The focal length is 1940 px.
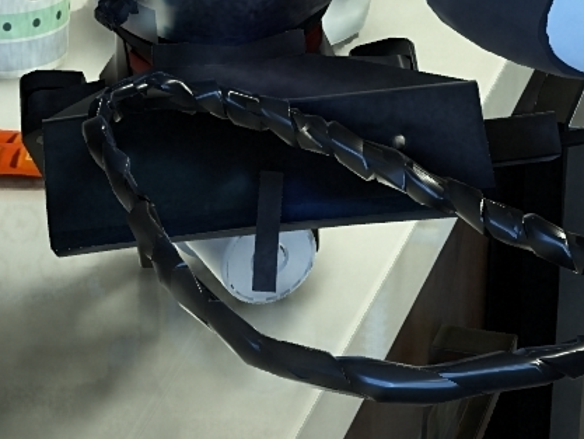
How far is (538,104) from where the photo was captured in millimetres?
1055

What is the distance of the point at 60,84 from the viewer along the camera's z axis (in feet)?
2.233

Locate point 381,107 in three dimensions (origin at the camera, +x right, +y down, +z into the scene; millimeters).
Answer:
(27, -33, 575)

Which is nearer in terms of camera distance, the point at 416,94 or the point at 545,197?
the point at 416,94

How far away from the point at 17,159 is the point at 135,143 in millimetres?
272

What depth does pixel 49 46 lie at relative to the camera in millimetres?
945

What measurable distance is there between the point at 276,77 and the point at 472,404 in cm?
34.2

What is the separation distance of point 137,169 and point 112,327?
0.524 feet

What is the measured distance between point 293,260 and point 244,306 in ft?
0.084

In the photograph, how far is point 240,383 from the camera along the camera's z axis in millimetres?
679

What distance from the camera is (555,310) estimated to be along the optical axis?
108.1 centimetres

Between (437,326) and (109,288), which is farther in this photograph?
(437,326)

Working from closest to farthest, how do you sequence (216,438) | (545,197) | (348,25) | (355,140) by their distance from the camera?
(355,140), (216,438), (348,25), (545,197)

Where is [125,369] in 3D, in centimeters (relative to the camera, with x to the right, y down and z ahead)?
(-5.9, 5.3, 68.7)

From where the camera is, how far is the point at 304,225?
0.580 meters

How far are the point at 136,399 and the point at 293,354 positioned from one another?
0.215m

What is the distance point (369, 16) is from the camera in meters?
1.024

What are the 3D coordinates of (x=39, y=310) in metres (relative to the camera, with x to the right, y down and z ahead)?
(-0.095, 0.034, 0.727)

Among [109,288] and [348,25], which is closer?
[109,288]

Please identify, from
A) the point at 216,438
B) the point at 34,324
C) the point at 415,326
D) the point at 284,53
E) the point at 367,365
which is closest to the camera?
the point at 367,365

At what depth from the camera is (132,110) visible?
547 mm

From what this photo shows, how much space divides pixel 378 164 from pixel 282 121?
0.099 ft

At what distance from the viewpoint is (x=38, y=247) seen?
0.775 m
